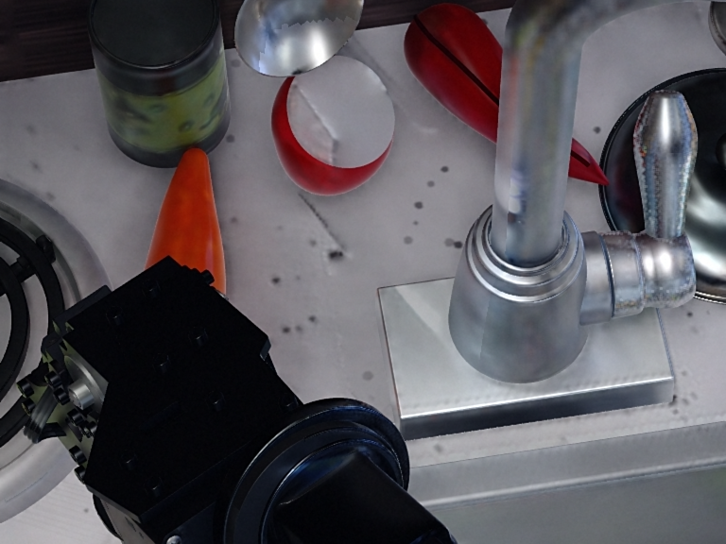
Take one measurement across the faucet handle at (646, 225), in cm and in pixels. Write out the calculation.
Real size ≈ 6.8 cm
Edge pixels: (645, 306), (648, 95)
Apparent size = √((648 − 645)² + (306 − 95)²) = 211 px
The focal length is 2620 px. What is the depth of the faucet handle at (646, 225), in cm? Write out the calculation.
Depth = focal length × real size ÷ apparent size = 2620 × 6.8 ÷ 211 = 84.4 cm
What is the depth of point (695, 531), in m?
0.894
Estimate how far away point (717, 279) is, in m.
0.886
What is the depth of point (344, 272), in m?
0.897
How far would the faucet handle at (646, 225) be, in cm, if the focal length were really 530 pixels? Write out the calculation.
Depth = focal length × real size ÷ apparent size = 530 × 6.8 ÷ 211 = 17.1 cm
